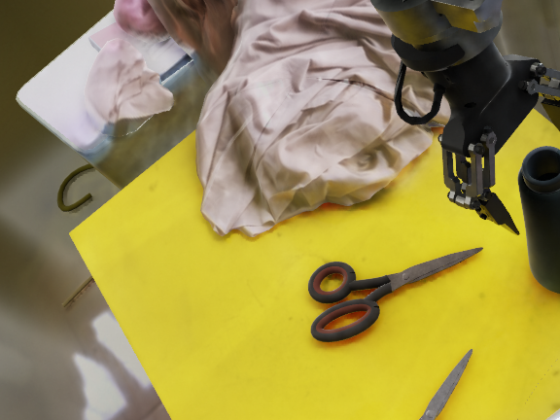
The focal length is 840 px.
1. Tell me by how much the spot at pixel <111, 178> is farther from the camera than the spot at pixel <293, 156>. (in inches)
around 10.8 inches
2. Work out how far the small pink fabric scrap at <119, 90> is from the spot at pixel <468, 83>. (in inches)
around 24.4 inches
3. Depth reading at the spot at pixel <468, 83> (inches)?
around 22.7 inches
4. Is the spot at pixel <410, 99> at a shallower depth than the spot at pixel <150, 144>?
yes
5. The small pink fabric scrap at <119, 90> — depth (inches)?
around 43.1 inches
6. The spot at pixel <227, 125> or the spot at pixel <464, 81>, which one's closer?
the spot at pixel <464, 81>
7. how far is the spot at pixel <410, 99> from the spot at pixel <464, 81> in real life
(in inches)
around 12.8 inches
